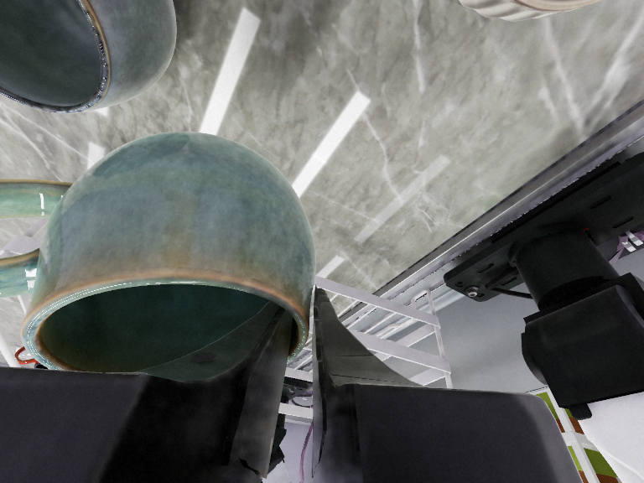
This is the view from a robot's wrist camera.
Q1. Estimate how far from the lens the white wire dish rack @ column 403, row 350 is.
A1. 29.9 centimeters.

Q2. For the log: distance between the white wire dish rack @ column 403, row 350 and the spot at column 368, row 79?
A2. 24.9 centimeters.

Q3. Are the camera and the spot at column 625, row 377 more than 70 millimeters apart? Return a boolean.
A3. True

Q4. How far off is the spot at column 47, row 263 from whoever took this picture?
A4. 8.6 centimeters.

